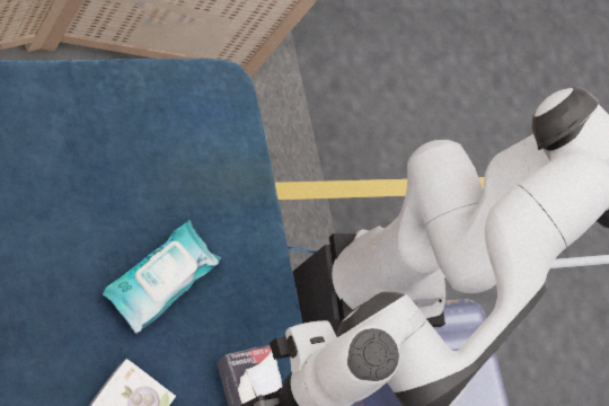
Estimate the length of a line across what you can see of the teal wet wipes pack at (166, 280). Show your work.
Physical size ~ 8.6 cm
Edge pixels: (146, 257), (179, 296)
Size in the image = sqrt((179 - 146)**2 + (296 - 257)**2) = 51 px
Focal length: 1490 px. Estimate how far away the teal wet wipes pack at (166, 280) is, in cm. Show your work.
Distance from the camera = focal length * physical size / size in the image = 1490 * 8.6 / 51 = 251.3 cm
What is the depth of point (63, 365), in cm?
239.3
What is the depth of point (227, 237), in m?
2.60
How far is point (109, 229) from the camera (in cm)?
251.2
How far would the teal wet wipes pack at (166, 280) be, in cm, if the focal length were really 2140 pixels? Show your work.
Distance from the camera = focal length * physical size / size in the image = 2140 * 8.6 / 51 = 360.9 cm
